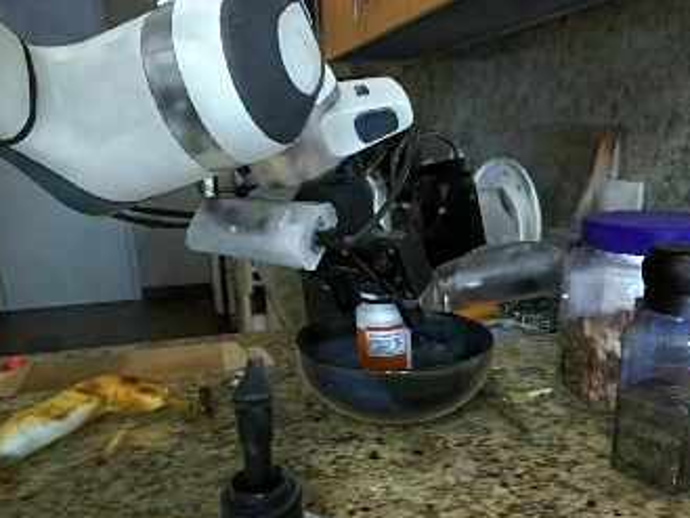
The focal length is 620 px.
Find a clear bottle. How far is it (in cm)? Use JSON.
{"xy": [661, 376], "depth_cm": 42.7}
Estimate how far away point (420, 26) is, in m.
1.390
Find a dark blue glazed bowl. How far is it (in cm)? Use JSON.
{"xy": [332, 349], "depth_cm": 65.6}
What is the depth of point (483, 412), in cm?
57.9
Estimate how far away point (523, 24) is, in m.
1.398
